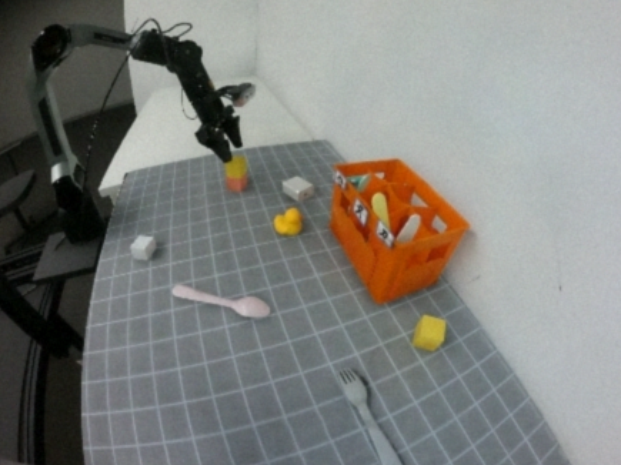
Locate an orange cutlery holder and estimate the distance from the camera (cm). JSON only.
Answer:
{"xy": [391, 261], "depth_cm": 34.3}

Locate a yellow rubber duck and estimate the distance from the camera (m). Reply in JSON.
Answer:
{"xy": [280, 221], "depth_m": 0.499}

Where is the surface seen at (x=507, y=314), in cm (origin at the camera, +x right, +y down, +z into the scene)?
(29.1, 12.2, 33.5)

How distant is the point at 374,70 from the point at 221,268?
500 millimetres

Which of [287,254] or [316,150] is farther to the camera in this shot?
[316,150]

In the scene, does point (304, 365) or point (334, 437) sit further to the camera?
point (304, 365)

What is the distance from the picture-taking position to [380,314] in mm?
394

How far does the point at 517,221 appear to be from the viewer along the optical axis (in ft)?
0.99

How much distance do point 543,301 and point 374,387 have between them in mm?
251

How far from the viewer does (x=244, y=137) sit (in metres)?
0.91

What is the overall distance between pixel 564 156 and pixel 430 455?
0.38 metres

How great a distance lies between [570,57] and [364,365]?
453 mm

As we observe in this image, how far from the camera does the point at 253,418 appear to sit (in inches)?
10.82

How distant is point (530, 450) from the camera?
21.5 centimetres

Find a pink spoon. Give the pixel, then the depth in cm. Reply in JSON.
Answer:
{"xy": [250, 307], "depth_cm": 38.0}

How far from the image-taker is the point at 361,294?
16.54 inches

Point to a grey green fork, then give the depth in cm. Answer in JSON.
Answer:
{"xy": [354, 391], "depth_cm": 29.6}

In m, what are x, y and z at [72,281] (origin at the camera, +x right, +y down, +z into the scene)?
(-1.442, 0.284, 1.261)

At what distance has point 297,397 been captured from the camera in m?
0.30

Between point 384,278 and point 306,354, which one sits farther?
point 384,278

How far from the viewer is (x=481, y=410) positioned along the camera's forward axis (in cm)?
27.5
